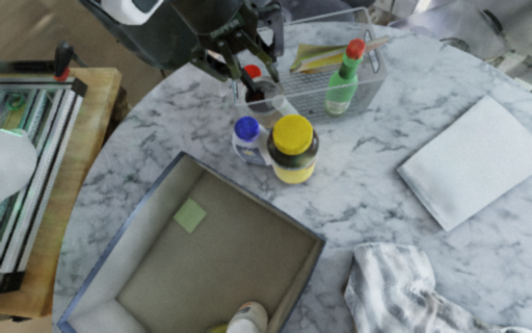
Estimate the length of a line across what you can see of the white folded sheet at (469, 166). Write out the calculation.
Real size ≈ 24.1 cm
Edges: (424, 204), (521, 124)
Apparent size = √((521 - 424)² + (204 - 124)²) = 126 px
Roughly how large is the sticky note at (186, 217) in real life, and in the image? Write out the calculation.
Real size ≈ 5.1 cm
Edges: (181, 225), (198, 205)
Apparent size = √((198 - 181)² + (225 - 205)²) = 26 px
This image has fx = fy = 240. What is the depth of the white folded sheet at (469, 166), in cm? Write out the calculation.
Depth = focal length · real size / apparent size = 240 · 24.1 / 126 = 45.9 cm
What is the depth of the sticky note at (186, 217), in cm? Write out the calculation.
Depth = focal length · real size / apparent size = 240 · 5.1 / 26 = 47.1 cm
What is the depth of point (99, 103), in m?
0.622
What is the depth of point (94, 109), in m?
0.618
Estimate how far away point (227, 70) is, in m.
0.350
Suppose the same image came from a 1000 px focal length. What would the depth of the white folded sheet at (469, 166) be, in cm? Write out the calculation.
Depth = focal length · real size / apparent size = 1000 · 24.1 / 126 = 191.3 cm
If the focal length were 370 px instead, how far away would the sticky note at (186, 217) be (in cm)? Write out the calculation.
Depth = focal length · real size / apparent size = 370 · 5.1 / 26 = 72.6 cm
